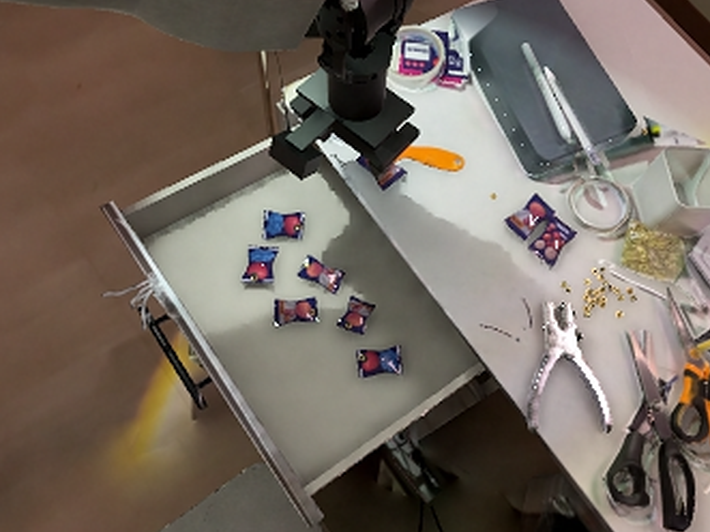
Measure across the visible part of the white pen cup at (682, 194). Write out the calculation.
True size ≈ 11.7 cm
Opposite edges: (667, 148), (696, 233)
Apparent size = √((696 - 667)² + (233 - 148)²) = 90 px
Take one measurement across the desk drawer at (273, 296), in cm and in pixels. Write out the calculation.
True size ≈ 41.7 cm
Opposite edges: (185, 178), (383, 443)
Apparent size = √((383 - 185)² + (443 - 178)²) = 331 px
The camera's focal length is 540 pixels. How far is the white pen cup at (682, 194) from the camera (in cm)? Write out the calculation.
Distance from the camera = focal length · true size / apparent size = 540 · 11.7 / 90 = 70.2 cm
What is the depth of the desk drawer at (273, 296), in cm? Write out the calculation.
Distance from the camera = focal length · true size / apparent size = 540 · 41.7 / 331 = 68.0 cm
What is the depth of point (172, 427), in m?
1.254
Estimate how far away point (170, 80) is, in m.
1.567
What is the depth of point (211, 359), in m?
0.605
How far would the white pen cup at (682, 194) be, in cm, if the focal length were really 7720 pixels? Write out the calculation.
Distance from the camera = focal length · true size / apparent size = 7720 · 11.7 / 90 = 1003.6 cm
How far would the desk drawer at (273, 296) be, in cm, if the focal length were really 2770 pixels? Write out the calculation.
Distance from the camera = focal length · true size / apparent size = 2770 · 41.7 / 331 = 349.0 cm
